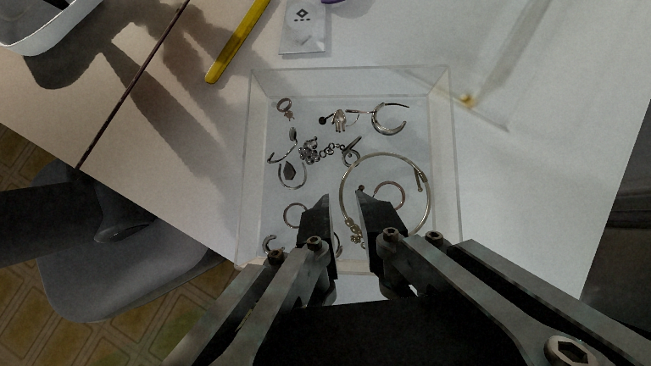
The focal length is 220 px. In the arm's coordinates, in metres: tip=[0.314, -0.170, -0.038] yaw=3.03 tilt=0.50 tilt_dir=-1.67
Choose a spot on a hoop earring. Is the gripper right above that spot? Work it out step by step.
Hoop earring: pixel (373, 118)
Spot straight below the gripper: (342, 196)
Error right in the picture ≈ 0.029 m
Error up in the picture ≈ 0.053 m
Picture right, in the arm's axes = (cos(yaw), sin(yaw)) = (cos(3.03), sin(3.03)) = (-0.994, 0.111)
Picture up, in the arm's axes = (-sin(yaw), cos(yaw)) = (-0.111, -0.994)
Move = error right × picture right + error up × picture up = 0.029 × (-0.994, 0.111) + 0.053 × (-0.111, -0.994) = (-0.035, -0.049) m
Target = tip + move = (0.314, -0.170) + (-0.035, -0.049) = (0.279, -0.219) m
Length of the move = √((-0.035)² + (-0.049)²) = 0.060 m
Lined up (within 0.02 m)? 0.060 ≥ 0.02, so no
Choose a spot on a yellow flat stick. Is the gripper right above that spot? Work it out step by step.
Yellow flat stick: pixel (251, 18)
Spot straight below the gripper: (342, 196)
Error right in the picture ≈ -0.055 m
Error up in the picture ≈ 0.156 m
Picture right, in the arm's axes = (cos(yaw), sin(yaw)) = (cos(3.03), sin(3.03)) = (-0.994, 0.111)
Picture up, in the arm's axes = (-sin(yaw), cos(yaw)) = (-0.111, -0.994)
Move = error right × picture right + error up × picture up = -0.055 × (-0.994, 0.111) + 0.156 × (-0.111, -0.994) = (0.037, -0.161) m
Target = tip + move = (0.314, -0.170) + (0.037, -0.161) = (0.351, -0.331) m
Length of the move = √(0.037² + (-0.161)²) = 0.165 m
Lined up (within 0.02 m)? 0.165 ≥ 0.02, so no
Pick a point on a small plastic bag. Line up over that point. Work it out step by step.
Small plastic bag: pixel (302, 13)
Spot straight below the gripper: (342, 196)
Error right in the picture ≈ -0.012 m
Error up in the picture ≈ 0.155 m
Picture right, in the arm's axes = (cos(yaw), sin(yaw)) = (cos(3.03), sin(3.03)) = (-0.994, 0.111)
Picture up, in the arm's axes = (-sin(yaw), cos(yaw)) = (-0.111, -0.994)
Move = error right × picture right + error up × picture up = -0.012 × (-0.994, 0.111) + 0.155 × (-0.111, -0.994) = (-0.005, -0.155) m
Target = tip + move = (0.314, -0.170) + (-0.005, -0.155) = (0.309, -0.325) m
Length of the move = √((-0.005)² + (-0.155)²) = 0.155 m
Lined up already (within 0.02 m)? 0.155 ≥ 0.02, so no
